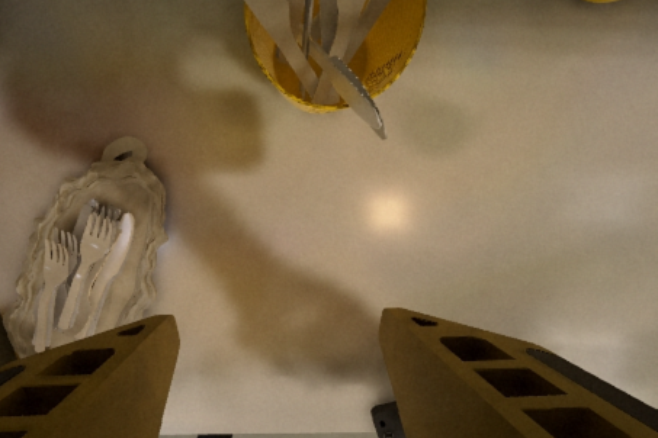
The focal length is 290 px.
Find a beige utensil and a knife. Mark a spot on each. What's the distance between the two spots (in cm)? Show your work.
Beige utensil: pixel (269, 3), depth ≈ 15.3 cm
Knife: pixel (118, 254), depth ≈ 29.4 cm
Offset in the image plane ≈ 21.8 cm
Depth offset = 29.4 − 15.3 = 14.1 cm
Distance = √(offset in the image plane² + depth offset²) = √(21.8² + 14.1²) = 26.0 cm
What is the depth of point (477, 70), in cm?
24.8
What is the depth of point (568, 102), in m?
0.253
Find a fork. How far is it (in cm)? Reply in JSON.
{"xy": [53, 276], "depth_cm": 27.7}
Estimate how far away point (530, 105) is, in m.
0.254
